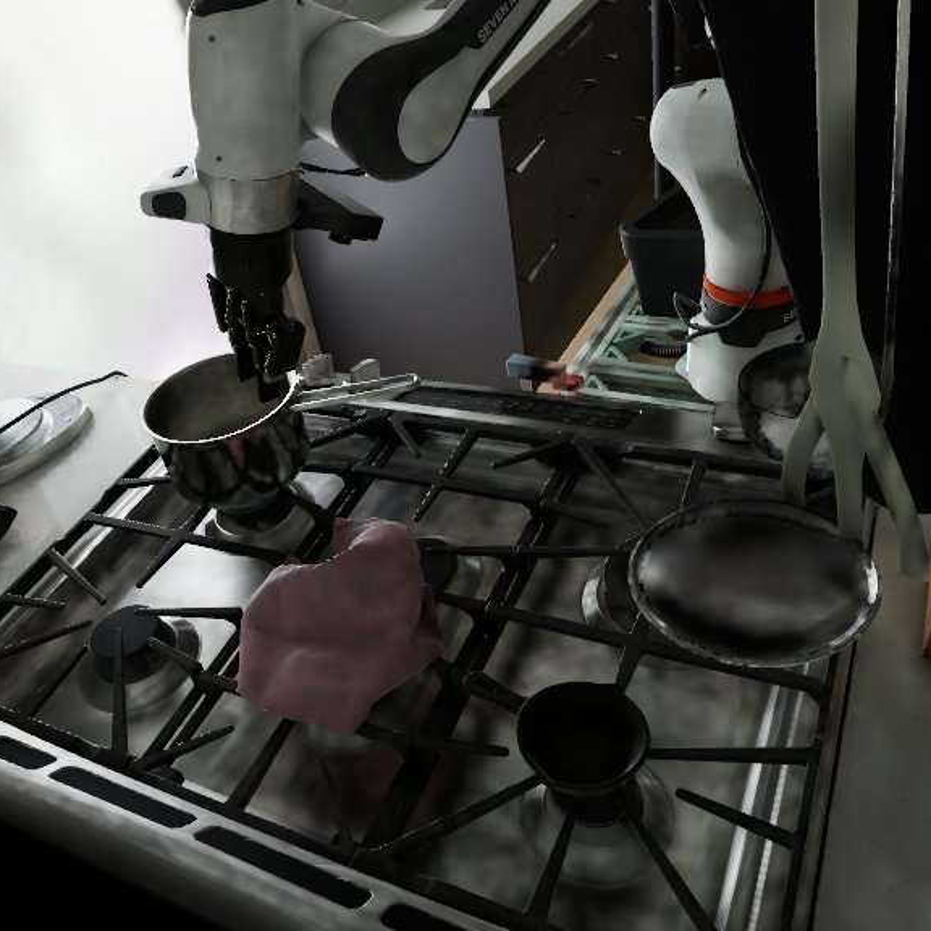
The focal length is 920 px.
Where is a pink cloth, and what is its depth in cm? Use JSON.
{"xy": [298, 621], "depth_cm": 79.7}
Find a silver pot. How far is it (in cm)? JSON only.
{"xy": [201, 437], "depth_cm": 109.4}
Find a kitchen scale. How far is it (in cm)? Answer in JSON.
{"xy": [28, 445], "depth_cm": 123.8}
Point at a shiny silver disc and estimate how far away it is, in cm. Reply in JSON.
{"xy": [749, 605], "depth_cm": 31.7}
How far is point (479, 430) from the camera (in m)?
1.02
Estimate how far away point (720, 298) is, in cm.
112.5
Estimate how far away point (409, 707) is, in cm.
83.7
